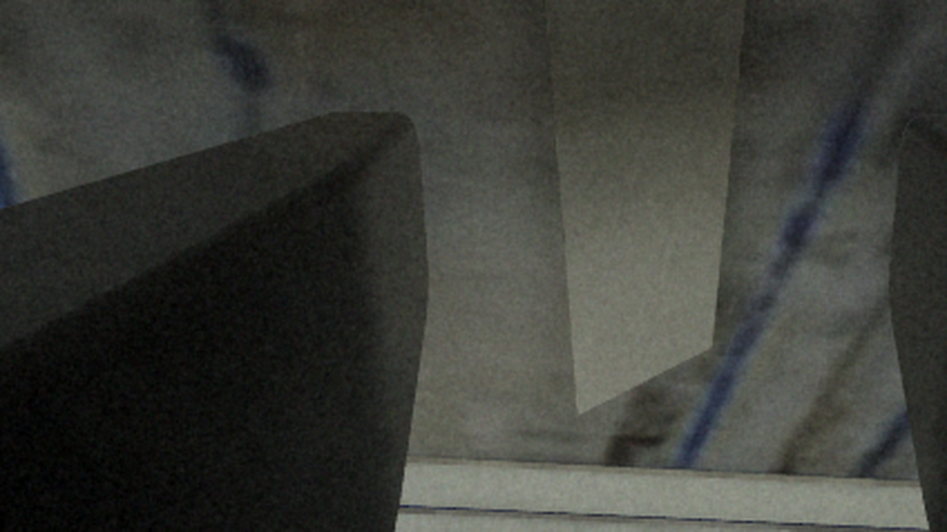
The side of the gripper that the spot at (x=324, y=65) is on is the left.
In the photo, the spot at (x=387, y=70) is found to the left of the gripper.
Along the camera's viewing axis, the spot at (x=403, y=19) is 0.08 metres out.
